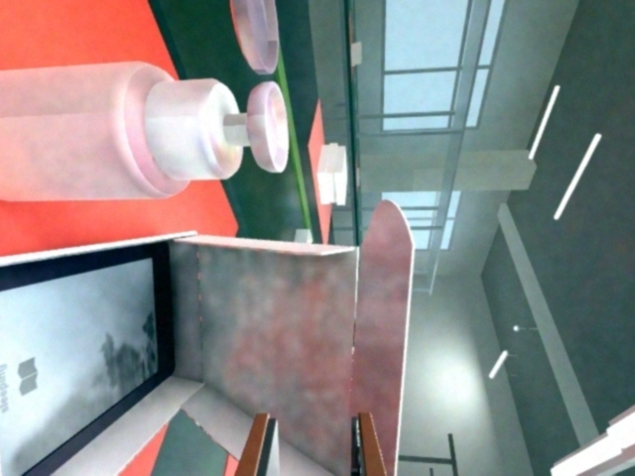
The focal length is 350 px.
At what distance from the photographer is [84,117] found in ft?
0.44

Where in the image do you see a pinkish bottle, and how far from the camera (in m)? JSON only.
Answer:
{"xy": [71, 148], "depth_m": 0.139}

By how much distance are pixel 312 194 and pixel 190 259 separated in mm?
790

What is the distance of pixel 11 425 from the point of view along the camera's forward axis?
0.17m

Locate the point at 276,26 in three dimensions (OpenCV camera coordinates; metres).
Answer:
(-0.017, -0.089, 0.148)

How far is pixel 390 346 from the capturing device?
174 millimetres

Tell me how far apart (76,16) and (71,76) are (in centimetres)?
12.1

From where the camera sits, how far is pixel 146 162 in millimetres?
145

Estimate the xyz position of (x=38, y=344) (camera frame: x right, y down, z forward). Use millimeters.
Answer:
(-143, 55, 184)

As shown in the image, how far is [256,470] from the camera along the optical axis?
0.10 meters

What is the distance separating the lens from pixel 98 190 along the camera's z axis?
0.15 metres

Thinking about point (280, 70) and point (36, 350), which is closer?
point (36, 350)

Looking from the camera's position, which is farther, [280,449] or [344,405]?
[280,449]

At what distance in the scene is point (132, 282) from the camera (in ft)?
0.84

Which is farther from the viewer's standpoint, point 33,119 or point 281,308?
point 281,308

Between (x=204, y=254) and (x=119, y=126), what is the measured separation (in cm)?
16.7

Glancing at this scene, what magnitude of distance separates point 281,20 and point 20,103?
69.8 centimetres

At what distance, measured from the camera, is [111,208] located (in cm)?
25.0
